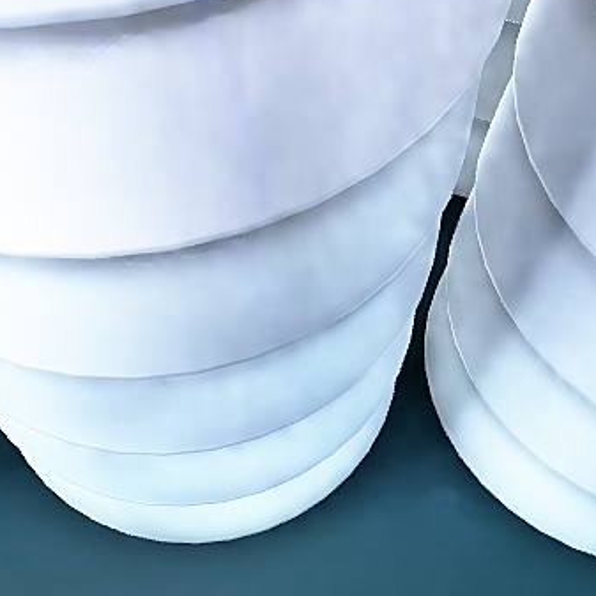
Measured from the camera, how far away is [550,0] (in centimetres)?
14.5

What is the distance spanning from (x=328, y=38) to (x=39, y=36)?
2.7cm

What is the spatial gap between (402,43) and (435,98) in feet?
0.049

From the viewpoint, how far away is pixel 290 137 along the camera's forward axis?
0.306 ft

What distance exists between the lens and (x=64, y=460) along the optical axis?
0.182m

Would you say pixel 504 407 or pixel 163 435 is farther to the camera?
pixel 504 407

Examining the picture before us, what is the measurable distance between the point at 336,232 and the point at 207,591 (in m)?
0.136

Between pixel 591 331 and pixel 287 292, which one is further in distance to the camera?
pixel 591 331

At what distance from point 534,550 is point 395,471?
1.61 inches

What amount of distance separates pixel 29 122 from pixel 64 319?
1.59 inches

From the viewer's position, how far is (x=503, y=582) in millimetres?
223

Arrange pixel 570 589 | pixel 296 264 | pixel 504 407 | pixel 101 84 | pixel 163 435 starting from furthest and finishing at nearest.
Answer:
1. pixel 570 589
2. pixel 504 407
3. pixel 163 435
4. pixel 296 264
5. pixel 101 84

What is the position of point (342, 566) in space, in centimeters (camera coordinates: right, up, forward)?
(1.2, -7.0, 22.4)

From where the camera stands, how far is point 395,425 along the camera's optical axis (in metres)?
0.243

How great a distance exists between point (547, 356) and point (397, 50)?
0.096 m

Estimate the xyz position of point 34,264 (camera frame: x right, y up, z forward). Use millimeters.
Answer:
(-33, 4, 107)

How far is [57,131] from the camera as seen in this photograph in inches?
3.28

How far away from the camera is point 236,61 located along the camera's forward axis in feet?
0.268

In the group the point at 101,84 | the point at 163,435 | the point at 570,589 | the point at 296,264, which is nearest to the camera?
the point at 101,84

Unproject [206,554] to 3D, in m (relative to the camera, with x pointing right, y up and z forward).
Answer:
(-0.024, -0.068, 0.224)

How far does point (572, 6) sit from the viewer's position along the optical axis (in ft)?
0.446

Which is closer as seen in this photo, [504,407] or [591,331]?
[591,331]

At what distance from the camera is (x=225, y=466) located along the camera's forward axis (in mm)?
177
